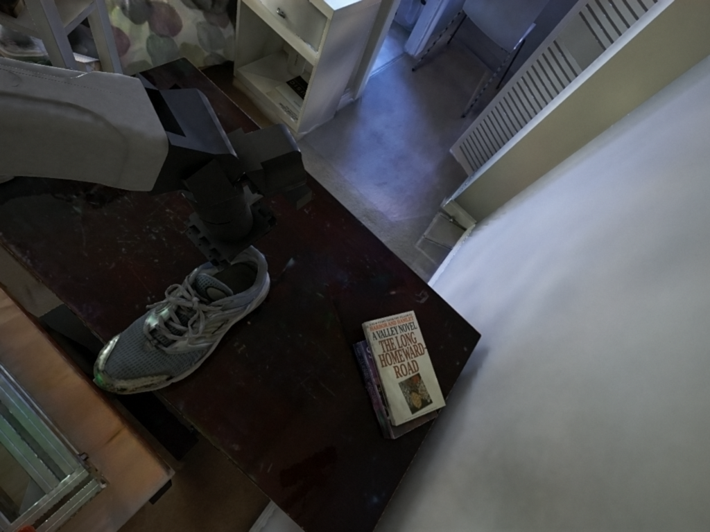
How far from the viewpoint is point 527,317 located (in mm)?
697

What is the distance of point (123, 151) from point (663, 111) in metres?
1.316

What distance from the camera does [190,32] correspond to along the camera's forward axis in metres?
1.378

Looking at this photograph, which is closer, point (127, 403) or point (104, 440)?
point (104, 440)

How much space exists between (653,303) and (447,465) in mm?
400

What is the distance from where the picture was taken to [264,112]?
1.743 meters

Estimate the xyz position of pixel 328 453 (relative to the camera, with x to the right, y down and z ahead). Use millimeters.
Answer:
(-42, 304, 529)

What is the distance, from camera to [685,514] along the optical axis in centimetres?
27.4

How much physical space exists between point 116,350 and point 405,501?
0.518m

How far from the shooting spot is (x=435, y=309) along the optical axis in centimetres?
70.7

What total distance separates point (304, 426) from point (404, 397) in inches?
6.81

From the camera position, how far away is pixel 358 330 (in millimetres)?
627

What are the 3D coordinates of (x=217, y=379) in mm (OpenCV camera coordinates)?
(-216, 179, 513)

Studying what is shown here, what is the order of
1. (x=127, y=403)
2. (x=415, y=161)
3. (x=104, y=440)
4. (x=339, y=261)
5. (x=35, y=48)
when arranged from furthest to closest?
(x=415, y=161) > (x=127, y=403) > (x=35, y=48) > (x=339, y=261) > (x=104, y=440)

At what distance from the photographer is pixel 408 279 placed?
71.3 cm

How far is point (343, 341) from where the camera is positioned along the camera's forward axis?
0.608 metres

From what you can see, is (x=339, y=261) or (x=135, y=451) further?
(x=339, y=261)

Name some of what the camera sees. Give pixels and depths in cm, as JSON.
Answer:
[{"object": "purple paperback book", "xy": [368, 378], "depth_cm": 58.3}, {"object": "grey shoe", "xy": [159, 337], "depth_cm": 42.3}]
